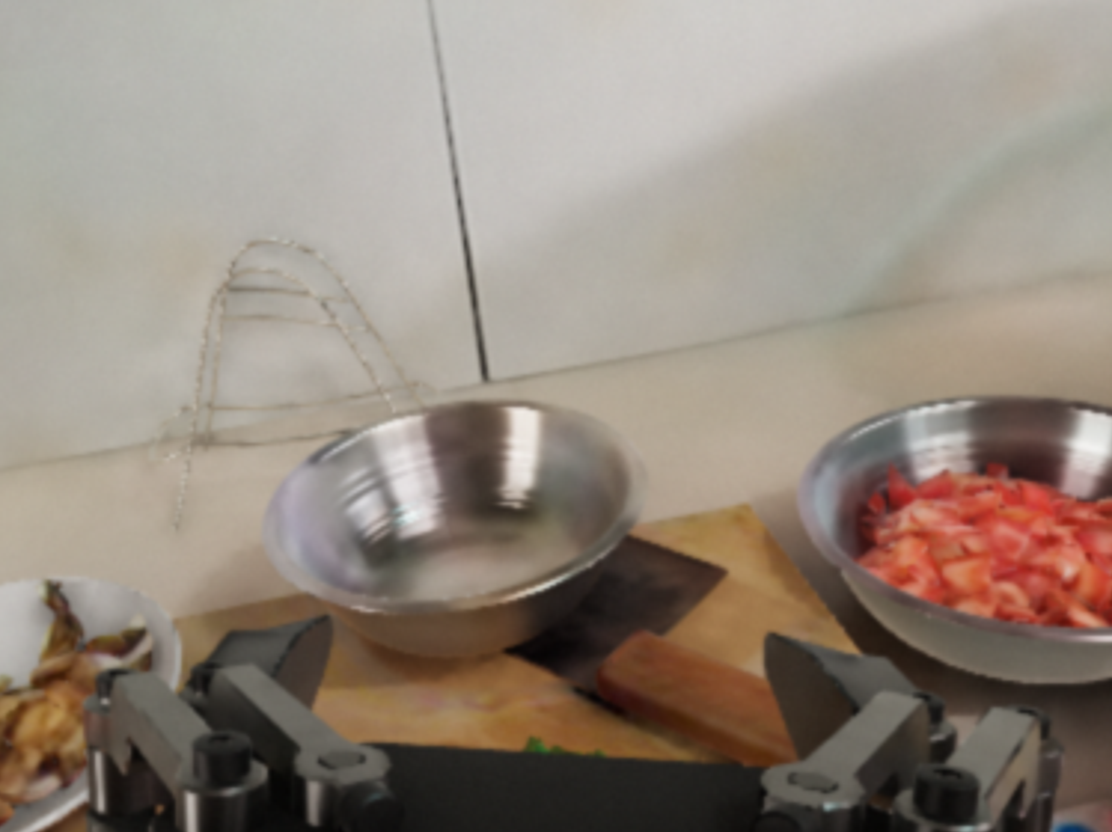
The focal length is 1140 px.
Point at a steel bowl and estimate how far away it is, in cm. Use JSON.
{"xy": [498, 512], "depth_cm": 55.9}
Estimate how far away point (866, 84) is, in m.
0.699
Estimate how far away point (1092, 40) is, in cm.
69.9
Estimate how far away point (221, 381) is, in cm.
75.6
